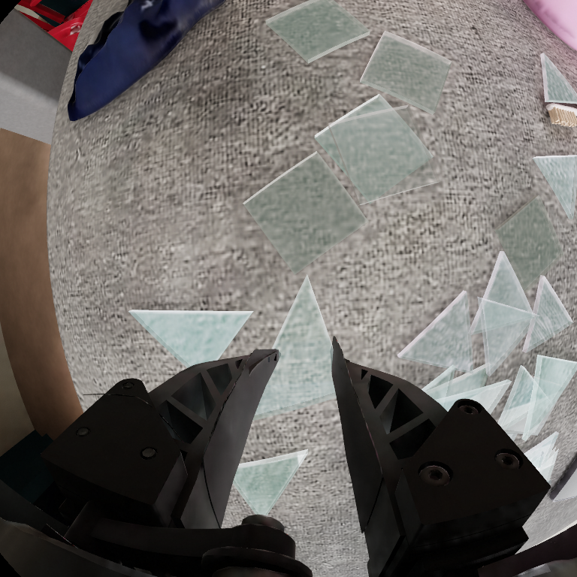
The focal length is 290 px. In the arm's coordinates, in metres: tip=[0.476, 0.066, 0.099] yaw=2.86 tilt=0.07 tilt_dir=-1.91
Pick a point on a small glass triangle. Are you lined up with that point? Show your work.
Small glass triangle: pixel (498, 336)
Spot straight below the gripper: (305, 324)
Error right in the picture ~ 0.125 m
Error up in the picture ~ -0.003 m
Picture right, in the arm's axes = (cos(yaw), sin(yaw)) = (cos(2.86), sin(2.86)) = (-0.961, 0.278)
Picture up, in the arm's axes = (-sin(yaw), cos(yaw)) = (-0.278, -0.961)
Move = error right * picture right + error up * picture up = 0.125 * (-0.961, 0.278) + (-0.003) * (-0.278, -0.961) = (-0.119, 0.038) m
Goal = tip + move = (0.476, 0.066) + (-0.119, 0.038) = (0.357, 0.104) m
Length of the move = sqrt((-0.119)**2 + 0.038**2) = 0.125 m
Lined up (within 0.02 m)? 0.125 >= 0.02, so no
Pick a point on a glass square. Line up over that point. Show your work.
Glass square: pixel (396, 162)
Spot straight below the gripper: (305, 324)
Error right in the picture ~ 0.045 m
Error up in the picture ~ 0.094 m
Picture right, in the arm's axes = (cos(yaw), sin(yaw)) = (cos(2.86), sin(2.86)) = (-0.961, 0.278)
Picture up, in the arm's axes = (-sin(yaw), cos(yaw)) = (-0.278, -0.961)
Move = error right * picture right + error up * picture up = 0.045 * (-0.961, 0.278) + 0.094 * (-0.278, -0.961) = (-0.069, -0.078) m
Goal = tip + move = (0.476, 0.066) + (-0.069, -0.078) = (0.407, -0.012) m
Length of the move = sqrt((-0.069)**2 + (-0.078)**2) = 0.104 m
Already lined up (within 0.02 m)? 0.104 >= 0.02, so no
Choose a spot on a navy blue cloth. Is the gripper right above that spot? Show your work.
Navy blue cloth: pixel (145, 23)
Spot straight below the gripper: (305, 324)
Error right in the picture ~ -0.119 m
Error up in the picture ~ 0.192 m
Picture right, in the arm's axes = (cos(yaw), sin(yaw)) = (cos(2.86), sin(2.86)) = (-0.961, 0.278)
Picture up, in the arm's axes = (-sin(yaw), cos(yaw)) = (-0.278, -0.961)
Move = error right * picture right + error up * picture up = -0.119 * (-0.961, 0.278) + 0.192 * (-0.278, -0.961) = (0.061, -0.218) m
Goal = tip + move = (0.476, 0.066) + (0.061, -0.218) = (0.537, -0.152) m
Length of the move = sqrt(0.061**2 + (-0.218)**2) = 0.226 m
Lined up (within 0.02 m)? 0.226 >= 0.02, so no
